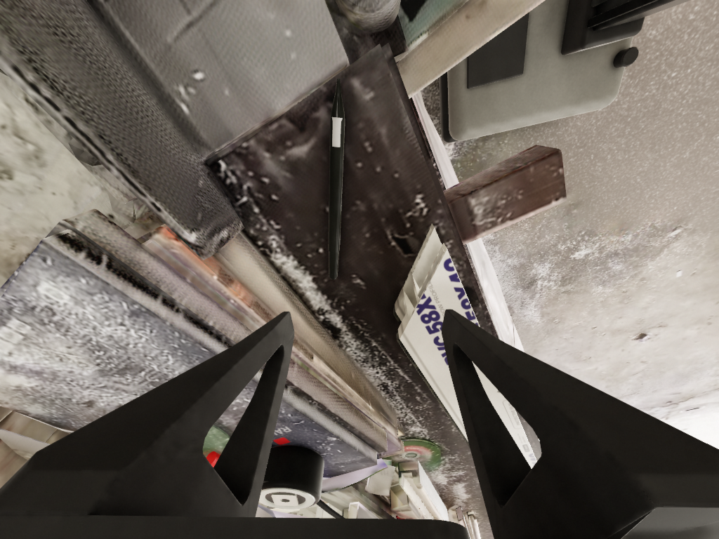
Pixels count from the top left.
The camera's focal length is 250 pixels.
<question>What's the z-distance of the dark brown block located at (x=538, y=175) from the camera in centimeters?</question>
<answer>17.6</answer>
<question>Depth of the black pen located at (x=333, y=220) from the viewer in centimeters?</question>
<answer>17.2</answer>
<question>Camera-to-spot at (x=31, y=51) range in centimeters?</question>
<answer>9.5</answer>
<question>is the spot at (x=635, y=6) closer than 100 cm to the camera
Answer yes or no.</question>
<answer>Yes</answer>
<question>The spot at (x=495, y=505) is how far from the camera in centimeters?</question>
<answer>7.3</answer>
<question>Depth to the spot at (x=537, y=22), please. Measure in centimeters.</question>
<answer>63.6</answer>
